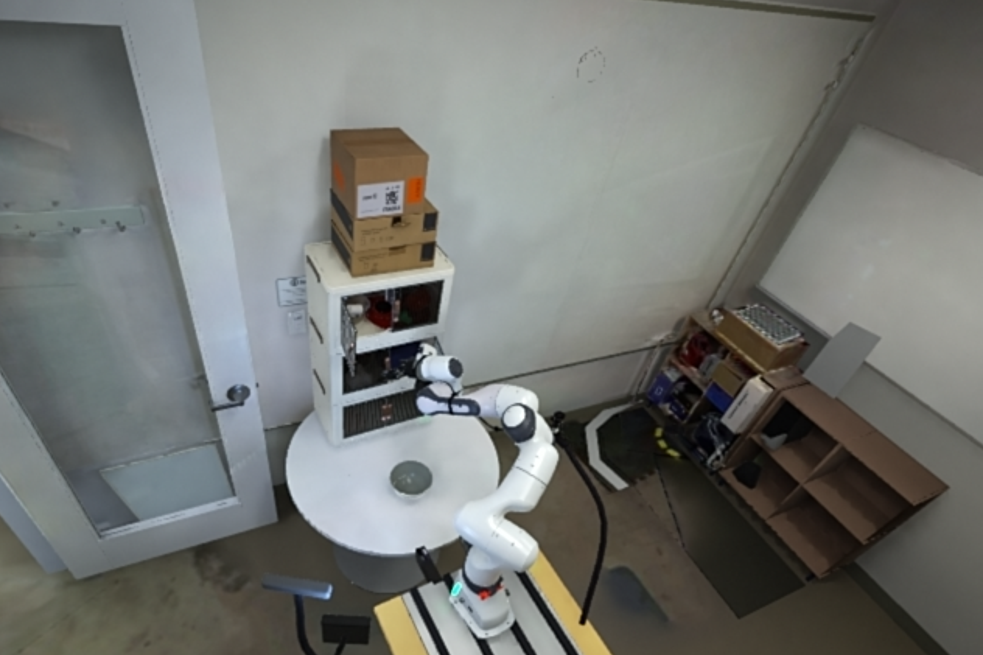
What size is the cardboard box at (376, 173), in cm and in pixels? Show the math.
Real span ~ 32.4 cm
Edges: (331, 175), (427, 171)
Span in the image = sqrt((427 - 331)**2 + (175 - 171)**2) = 96 px
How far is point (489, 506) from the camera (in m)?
1.476
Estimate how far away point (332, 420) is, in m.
2.191
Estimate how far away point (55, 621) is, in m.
2.335
